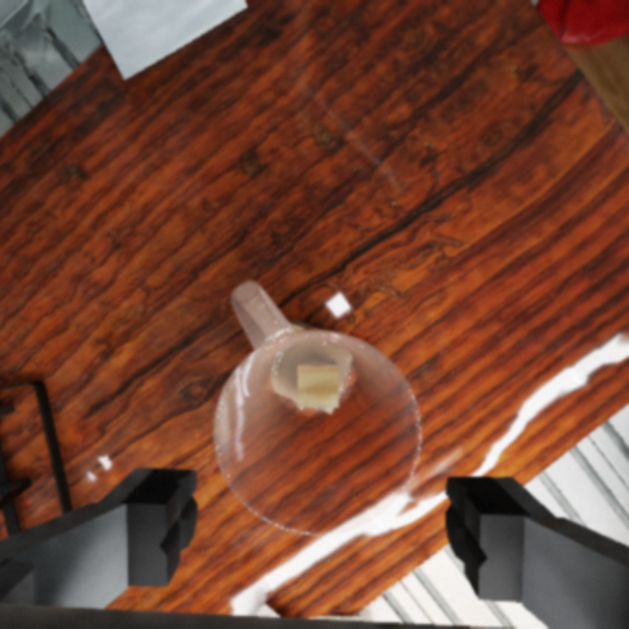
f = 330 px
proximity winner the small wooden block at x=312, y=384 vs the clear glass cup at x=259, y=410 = The clear glass cup.
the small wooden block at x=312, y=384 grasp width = 2.9 centimetres.
